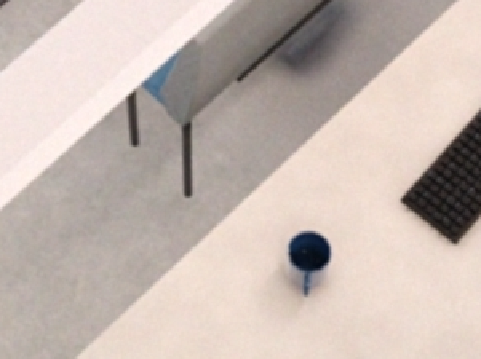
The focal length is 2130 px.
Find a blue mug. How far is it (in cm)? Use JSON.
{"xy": [307, 265], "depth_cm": 389.4}
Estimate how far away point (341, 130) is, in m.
4.025
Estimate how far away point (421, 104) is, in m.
4.040
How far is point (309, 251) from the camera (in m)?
3.906
